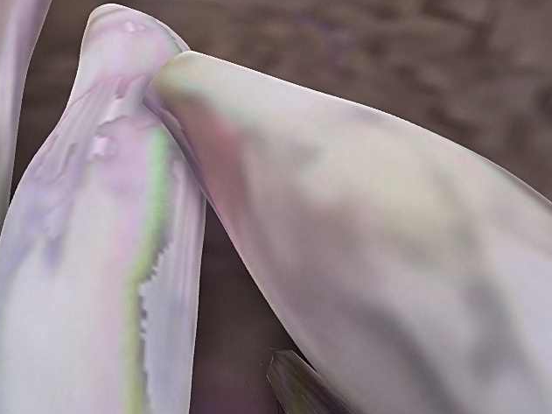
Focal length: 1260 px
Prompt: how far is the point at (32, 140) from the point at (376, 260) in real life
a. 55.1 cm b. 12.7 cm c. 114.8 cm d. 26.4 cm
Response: b

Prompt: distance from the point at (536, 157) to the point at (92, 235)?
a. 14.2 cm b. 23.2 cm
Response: a

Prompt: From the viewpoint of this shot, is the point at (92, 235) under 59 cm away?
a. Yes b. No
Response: a

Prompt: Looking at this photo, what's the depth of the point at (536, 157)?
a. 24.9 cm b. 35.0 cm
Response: b

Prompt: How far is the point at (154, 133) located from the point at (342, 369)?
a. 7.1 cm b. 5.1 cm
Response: a

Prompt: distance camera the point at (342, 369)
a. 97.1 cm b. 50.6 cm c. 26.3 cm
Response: c

